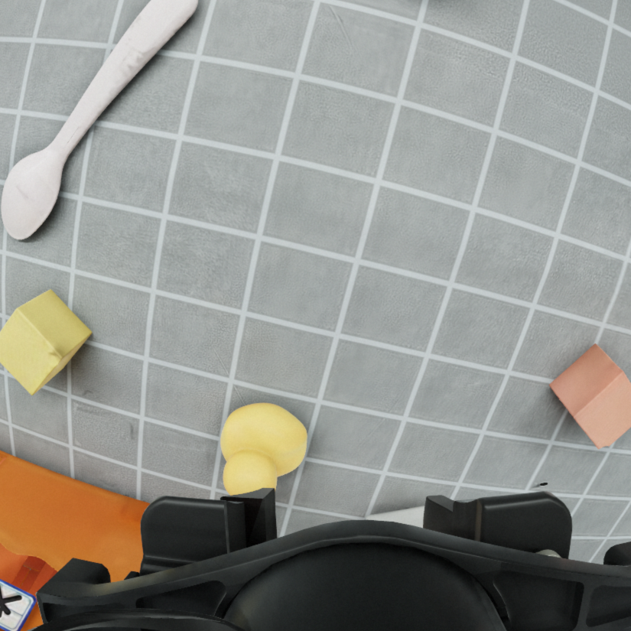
the yellow rubber duck at (257, 445) depth from viewpoint (cm) = 23.5
the pink spoon at (21, 190) depth from viewpoint (cm) = 20.6
the orange cube at (599, 397) depth from viewpoint (cm) = 20.9
the point at (620, 541) depth from viewpoint (cm) = 29.2
